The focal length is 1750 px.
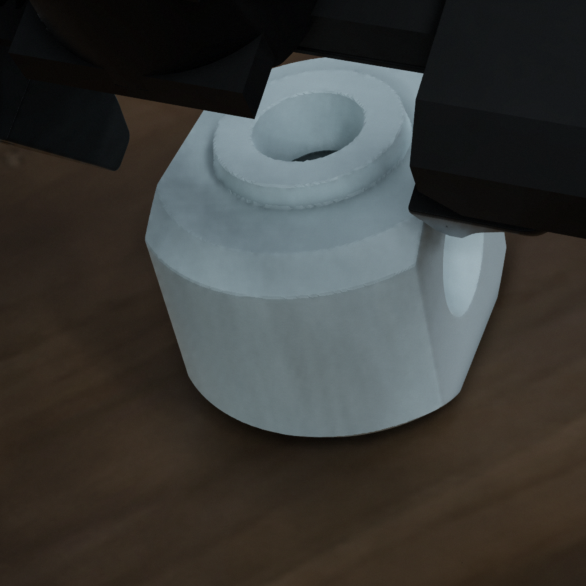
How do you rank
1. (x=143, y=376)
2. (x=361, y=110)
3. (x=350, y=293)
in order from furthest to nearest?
(x=143, y=376) → (x=361, y=110) → (x=350, y=293)

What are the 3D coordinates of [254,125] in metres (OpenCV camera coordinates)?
(-0.010, -0.042, 0.439)

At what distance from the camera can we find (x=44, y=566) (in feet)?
1.429

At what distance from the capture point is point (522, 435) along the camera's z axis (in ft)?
1.437

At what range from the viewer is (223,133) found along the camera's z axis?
438mm

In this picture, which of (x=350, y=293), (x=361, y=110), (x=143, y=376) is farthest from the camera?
(x=143, y=376)

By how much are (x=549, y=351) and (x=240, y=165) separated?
98mm

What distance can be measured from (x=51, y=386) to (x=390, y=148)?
0.126 meters

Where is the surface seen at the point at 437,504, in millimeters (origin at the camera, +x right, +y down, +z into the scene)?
(35, 51, 426)

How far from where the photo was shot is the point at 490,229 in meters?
0.343

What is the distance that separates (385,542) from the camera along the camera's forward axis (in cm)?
42.0

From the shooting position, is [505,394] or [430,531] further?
[505,394]

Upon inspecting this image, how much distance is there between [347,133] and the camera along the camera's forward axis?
0.447 metres

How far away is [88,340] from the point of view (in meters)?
0.497

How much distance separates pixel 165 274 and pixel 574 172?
147 mm

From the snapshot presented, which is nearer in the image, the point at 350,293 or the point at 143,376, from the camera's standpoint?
the point at 350,293

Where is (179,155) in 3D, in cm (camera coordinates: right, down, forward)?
(-2.9, -3.5, 44.6)

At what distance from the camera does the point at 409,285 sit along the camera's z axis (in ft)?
1.351

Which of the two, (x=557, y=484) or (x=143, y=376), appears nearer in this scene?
(x=557, y=484)

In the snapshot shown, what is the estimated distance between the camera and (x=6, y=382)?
490 mm

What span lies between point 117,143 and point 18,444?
0.090 meters

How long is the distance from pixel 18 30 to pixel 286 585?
0.154 meters

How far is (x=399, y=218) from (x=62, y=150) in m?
0.081
